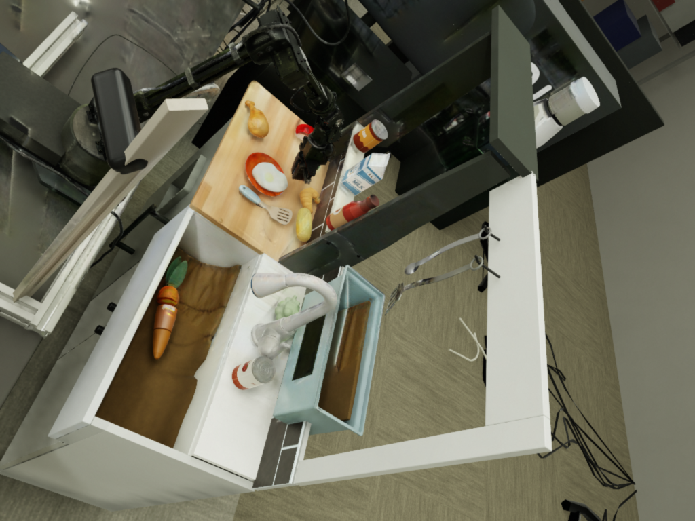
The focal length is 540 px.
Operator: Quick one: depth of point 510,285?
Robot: 659 mm
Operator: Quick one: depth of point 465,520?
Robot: 1969 mm
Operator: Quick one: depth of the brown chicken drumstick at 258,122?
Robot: 1076 mm
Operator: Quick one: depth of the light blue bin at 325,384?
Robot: 891 mm
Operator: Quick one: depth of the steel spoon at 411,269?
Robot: 788 mm
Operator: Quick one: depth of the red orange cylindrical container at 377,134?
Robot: 1068 mm
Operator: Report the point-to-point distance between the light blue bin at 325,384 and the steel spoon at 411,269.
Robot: 252 mm
